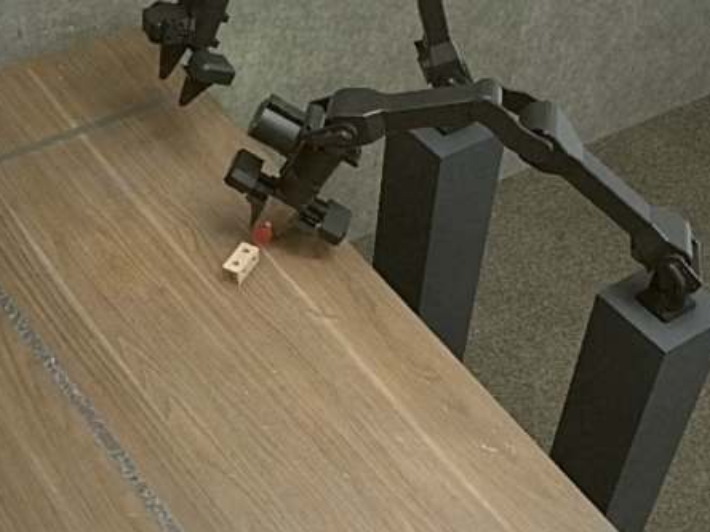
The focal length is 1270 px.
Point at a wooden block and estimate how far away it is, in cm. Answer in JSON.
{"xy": [242, 267], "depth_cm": 179.3}
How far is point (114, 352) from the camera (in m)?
1.71
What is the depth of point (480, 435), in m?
1.65
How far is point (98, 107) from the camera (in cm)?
205.2
